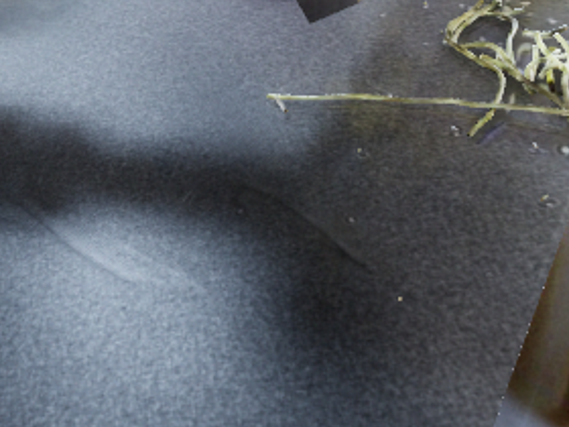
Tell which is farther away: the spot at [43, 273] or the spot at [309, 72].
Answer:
The spot at [309, 72].
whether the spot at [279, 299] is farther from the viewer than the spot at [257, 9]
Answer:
No.
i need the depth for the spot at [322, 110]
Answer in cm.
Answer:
26.0 centimeters.
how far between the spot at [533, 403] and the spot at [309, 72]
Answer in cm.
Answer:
16.3 centimeters.
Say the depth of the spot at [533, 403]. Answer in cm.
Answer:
17.8 centimeters.
